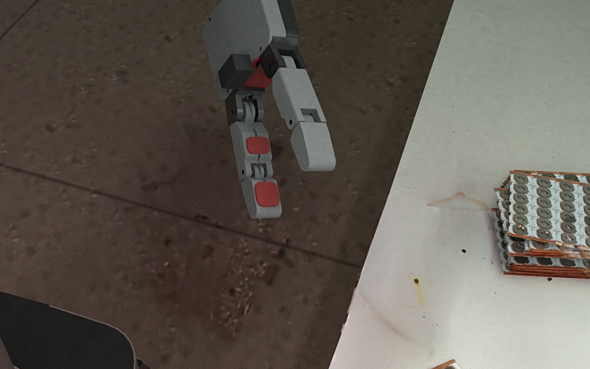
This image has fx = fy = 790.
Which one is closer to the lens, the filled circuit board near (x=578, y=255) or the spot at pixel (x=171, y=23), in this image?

filled circuit board near (x=578, y=255)

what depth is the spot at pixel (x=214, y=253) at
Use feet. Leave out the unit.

6.7

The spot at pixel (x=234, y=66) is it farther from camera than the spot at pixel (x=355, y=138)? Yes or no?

no

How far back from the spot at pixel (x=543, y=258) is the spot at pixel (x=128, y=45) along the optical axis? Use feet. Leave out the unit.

5.1

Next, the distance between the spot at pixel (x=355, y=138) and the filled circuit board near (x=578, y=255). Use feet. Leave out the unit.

4.5

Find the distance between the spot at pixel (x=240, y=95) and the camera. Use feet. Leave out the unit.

3.1

